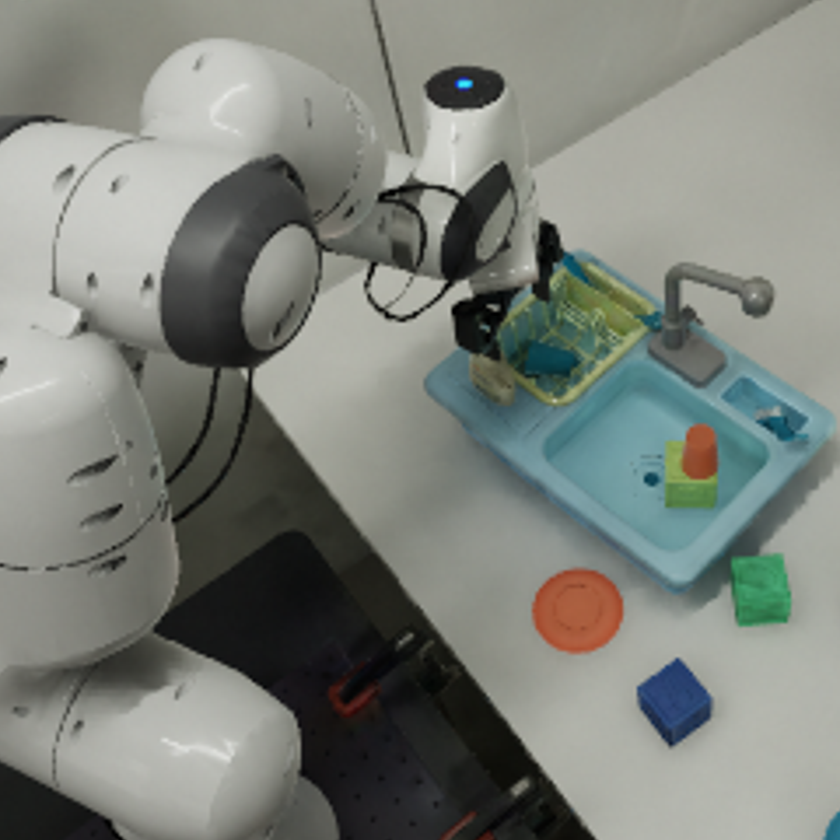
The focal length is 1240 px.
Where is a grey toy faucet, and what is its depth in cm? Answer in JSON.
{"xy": [698, 362], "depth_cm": 138.0}
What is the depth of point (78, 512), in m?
0.634
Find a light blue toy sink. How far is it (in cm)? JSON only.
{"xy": [593, 449], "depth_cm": 140.7}
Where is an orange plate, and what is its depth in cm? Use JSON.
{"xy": [572, 614], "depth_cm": 132.3}
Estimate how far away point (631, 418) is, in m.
1.429
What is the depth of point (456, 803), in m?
1.112
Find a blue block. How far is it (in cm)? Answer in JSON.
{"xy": [680, 701], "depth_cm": 121.0}
